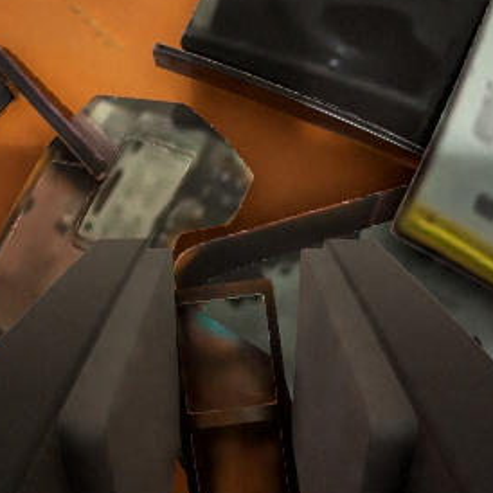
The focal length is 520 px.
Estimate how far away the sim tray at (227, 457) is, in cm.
6.9
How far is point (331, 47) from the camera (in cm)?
12.4
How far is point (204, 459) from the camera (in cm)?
6.9
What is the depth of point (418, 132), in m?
0.12
